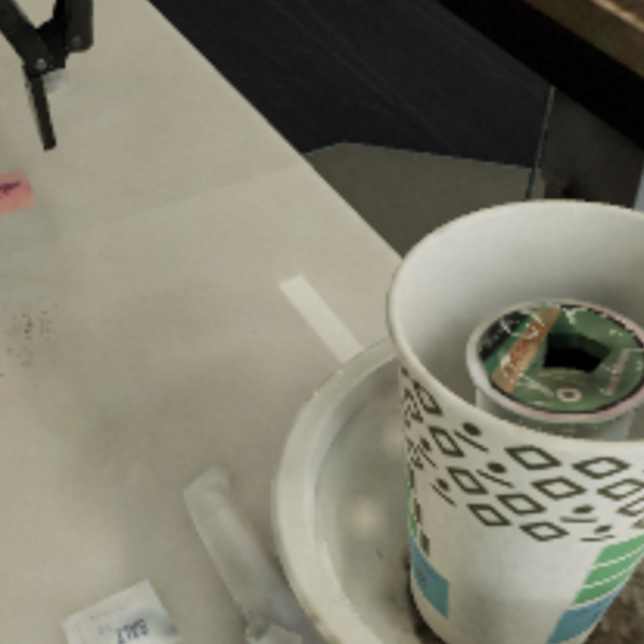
**Question:** Quick one: depth of the pink packet at (7, 197), in centimetres? Leave out the unit.
**Answer:** 49.0

**Question:** Quick one: depth of the paper cup at (527, 595), in centimetres? Leave out the unit.
**Answer:** 25.2

**Question:** Quick one: depth of the salt packet at (132, 630), in centimetres? Leave out the unit.
**Answer:** 29.8

**Question:** Quick one: depth of point (421, 318), in centimetres? Leave out the unit.
**Answer:** 26.4

**Question:** Quick one: depth of point (70, 455), in centimetres? Leave out the unit.
**Answer:** 36.0

